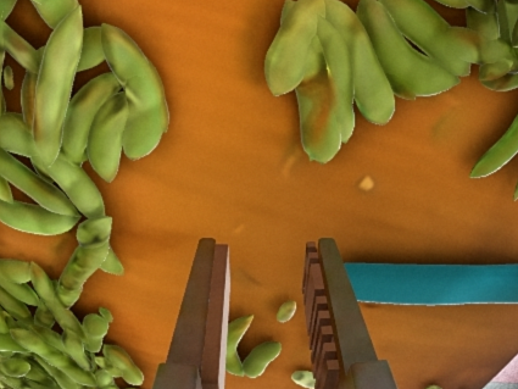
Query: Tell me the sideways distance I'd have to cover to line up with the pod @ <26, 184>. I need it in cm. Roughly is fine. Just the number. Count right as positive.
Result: -9
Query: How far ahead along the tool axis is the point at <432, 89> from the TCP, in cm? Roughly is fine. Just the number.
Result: 4
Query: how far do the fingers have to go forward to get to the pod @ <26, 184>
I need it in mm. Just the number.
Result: 37
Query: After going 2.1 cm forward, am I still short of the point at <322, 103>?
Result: yes
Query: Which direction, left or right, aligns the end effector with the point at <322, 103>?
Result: right
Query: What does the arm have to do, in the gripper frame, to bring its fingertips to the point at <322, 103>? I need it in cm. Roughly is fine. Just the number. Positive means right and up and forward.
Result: [2, 3, 4]
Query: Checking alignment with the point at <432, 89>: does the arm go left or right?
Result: right
